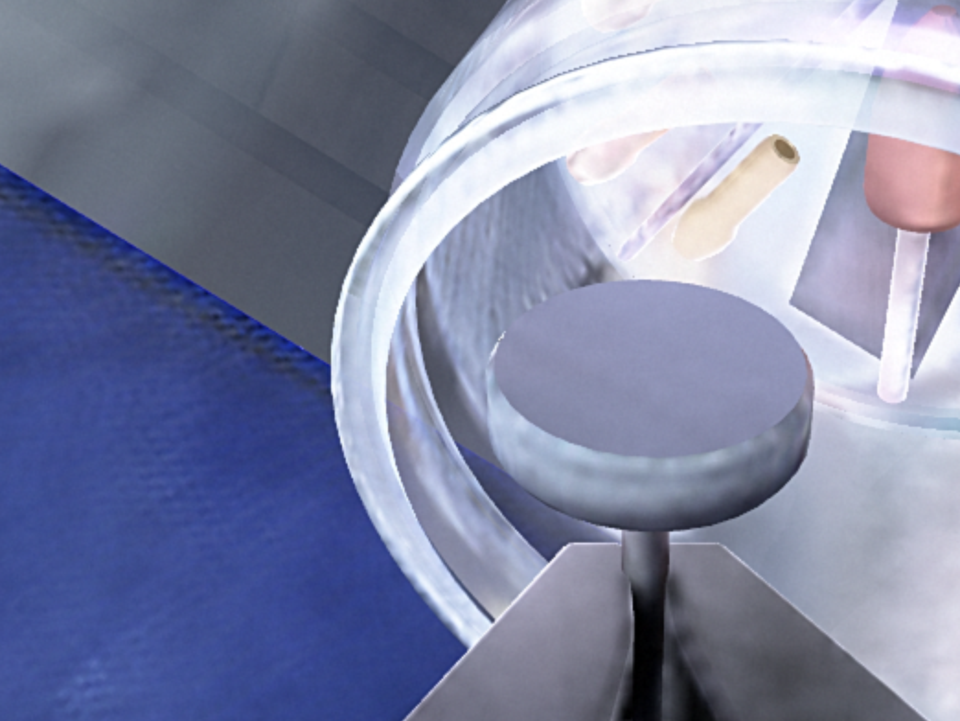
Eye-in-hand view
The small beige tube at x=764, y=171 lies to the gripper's right.
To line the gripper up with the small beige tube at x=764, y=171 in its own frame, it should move 0.013 m right and 0.020 m up.
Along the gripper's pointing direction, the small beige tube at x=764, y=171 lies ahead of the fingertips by 0.042 m.
